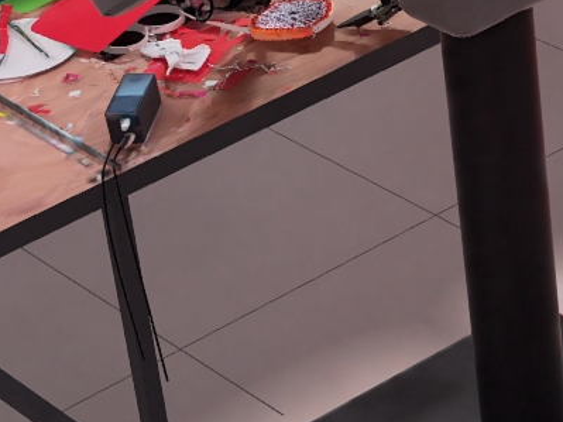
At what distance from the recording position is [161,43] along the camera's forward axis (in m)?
4.31

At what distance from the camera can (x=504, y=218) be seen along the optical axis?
394.6 centimetres

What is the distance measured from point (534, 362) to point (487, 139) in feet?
1.24

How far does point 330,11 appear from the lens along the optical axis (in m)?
4.29

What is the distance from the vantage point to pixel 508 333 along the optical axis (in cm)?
404.6

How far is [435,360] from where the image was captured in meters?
4.44

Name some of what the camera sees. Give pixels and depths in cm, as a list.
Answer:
- black power bank (134, 95): 409.0 cm
- rounded woven block (288, 24): 427.2 cm
- white round plate (19, 50): 436.9 cm

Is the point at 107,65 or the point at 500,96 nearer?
the point at 500,96

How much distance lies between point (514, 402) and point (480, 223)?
0.30 meters

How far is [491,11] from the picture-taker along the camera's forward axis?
12.321 ft

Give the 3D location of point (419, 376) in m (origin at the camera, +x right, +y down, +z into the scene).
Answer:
(0.216, 0.257, 4.407)

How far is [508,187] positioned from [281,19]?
0.55 m

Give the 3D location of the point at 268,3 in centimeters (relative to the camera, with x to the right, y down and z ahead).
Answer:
(-1.9, -31.0, 421.9)

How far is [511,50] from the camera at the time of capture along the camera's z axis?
3.82m

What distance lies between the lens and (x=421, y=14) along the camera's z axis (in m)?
3.79

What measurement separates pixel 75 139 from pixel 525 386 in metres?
0.74
